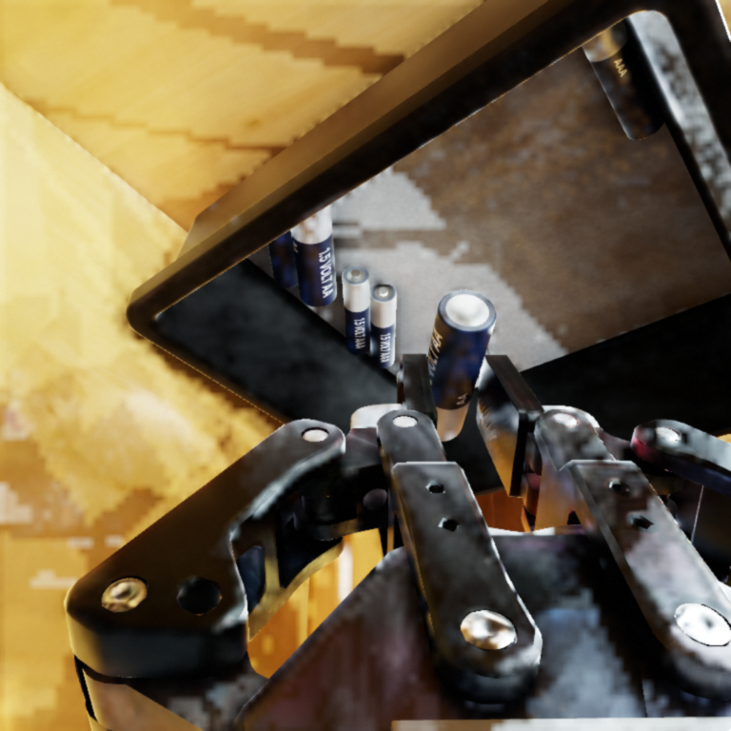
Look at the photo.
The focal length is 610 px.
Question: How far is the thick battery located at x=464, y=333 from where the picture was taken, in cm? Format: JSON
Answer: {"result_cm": 14.1}

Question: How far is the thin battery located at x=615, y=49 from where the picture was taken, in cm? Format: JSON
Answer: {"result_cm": 15.1}

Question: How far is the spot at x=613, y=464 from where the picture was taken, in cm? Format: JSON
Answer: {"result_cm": 10.2}

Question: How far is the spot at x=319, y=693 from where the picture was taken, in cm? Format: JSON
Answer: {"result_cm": 6.9}

